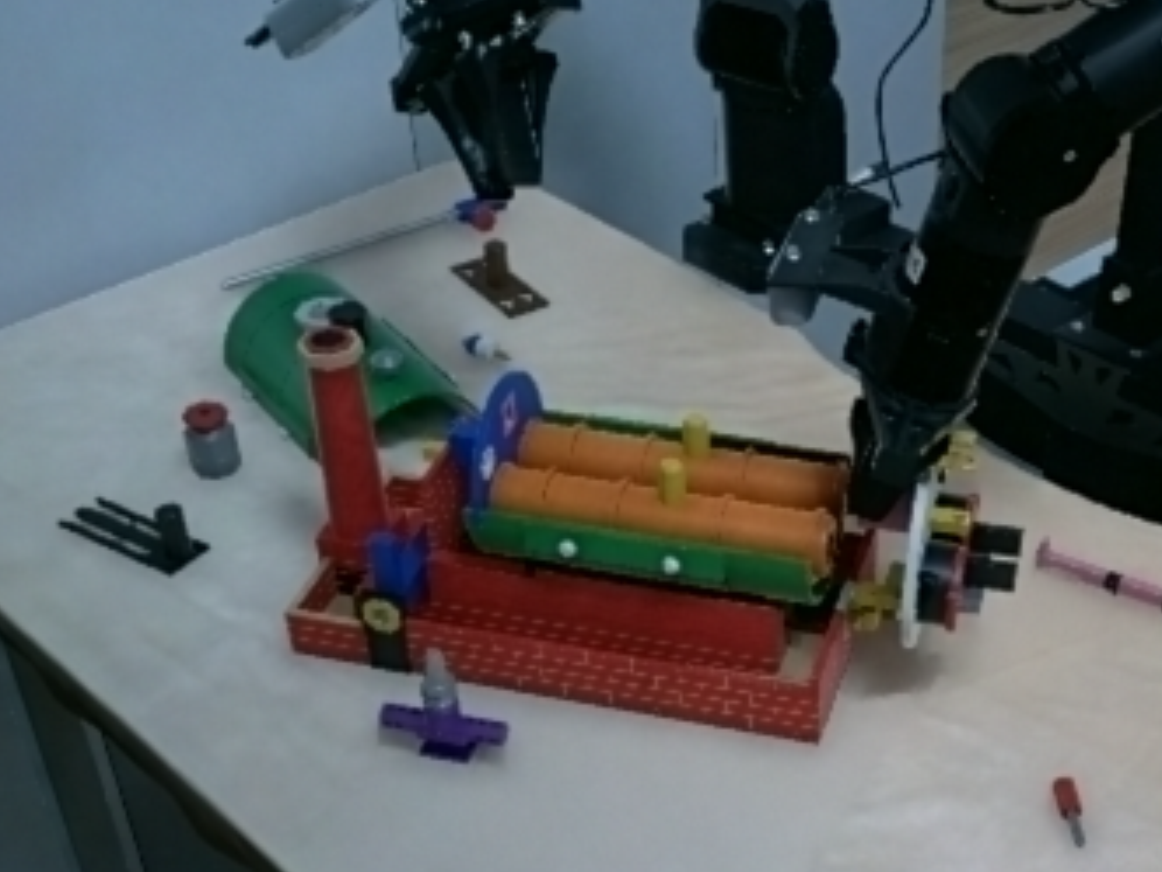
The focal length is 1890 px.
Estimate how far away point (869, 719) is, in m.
1.105
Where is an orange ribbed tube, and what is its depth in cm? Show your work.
Position in the image: (771, 534)
Edge pixels: (500, 465), (835, 542)
Apparent size = √((835 - 500)² + (542 - 465)²) = 344 px
Real size ≈ 20.3 cm
Depth = focal length × real size / apparent size = 1890 × 20.3 / 344 = 111.5 cm
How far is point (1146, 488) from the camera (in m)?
1.423
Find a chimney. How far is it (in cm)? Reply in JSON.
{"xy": [351, 471], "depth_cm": 112.1}
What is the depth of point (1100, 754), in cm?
108.5
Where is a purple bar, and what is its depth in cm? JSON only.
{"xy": [439, 744], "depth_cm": 107.7}
